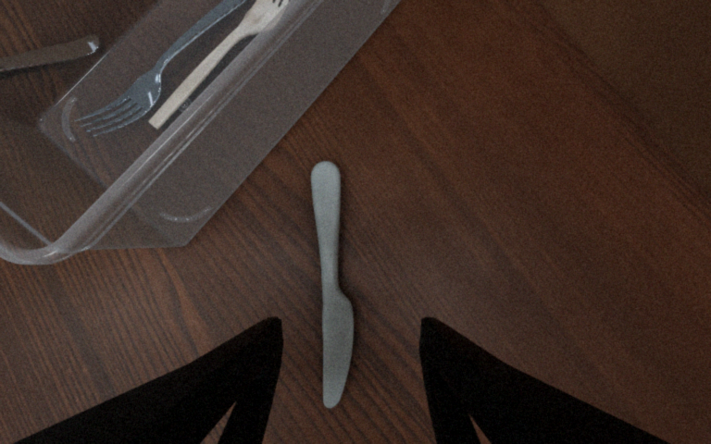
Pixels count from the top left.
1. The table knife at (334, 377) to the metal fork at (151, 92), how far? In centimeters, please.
25.6 cm
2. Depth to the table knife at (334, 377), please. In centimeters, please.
19.0 cm
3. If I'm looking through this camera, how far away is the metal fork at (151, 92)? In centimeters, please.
21.8 cm
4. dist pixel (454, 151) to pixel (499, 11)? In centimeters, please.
13.5 cm
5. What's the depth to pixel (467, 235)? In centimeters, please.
21.1 cm
